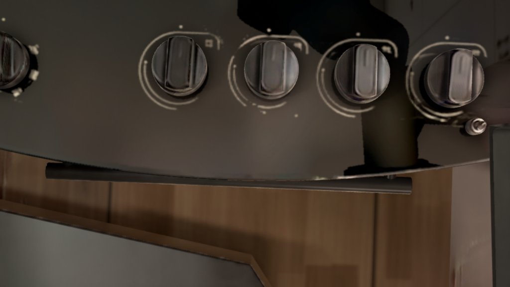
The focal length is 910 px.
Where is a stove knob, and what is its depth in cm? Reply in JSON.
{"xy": [272, 77], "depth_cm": 65.3}
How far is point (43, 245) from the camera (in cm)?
129.1
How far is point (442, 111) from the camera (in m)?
0.684
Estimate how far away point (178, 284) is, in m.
1.287
